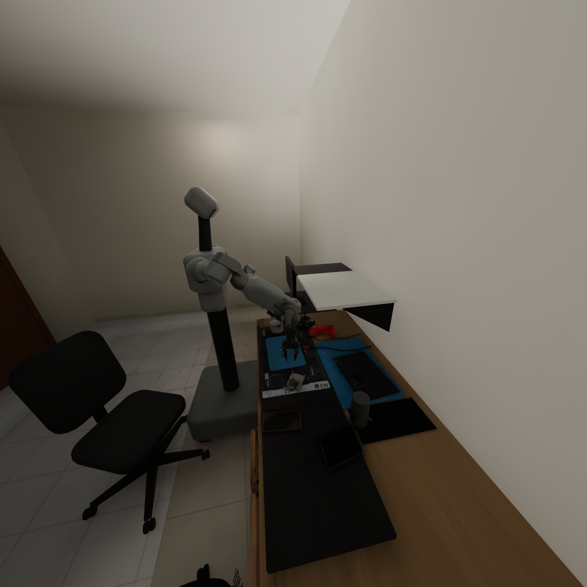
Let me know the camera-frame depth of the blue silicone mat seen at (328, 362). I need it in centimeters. 112.9cm
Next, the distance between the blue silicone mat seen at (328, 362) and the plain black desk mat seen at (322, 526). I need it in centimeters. 63.7cm
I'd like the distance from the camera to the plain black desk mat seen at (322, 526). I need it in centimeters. 55.3cm
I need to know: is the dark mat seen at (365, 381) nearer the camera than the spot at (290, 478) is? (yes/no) No
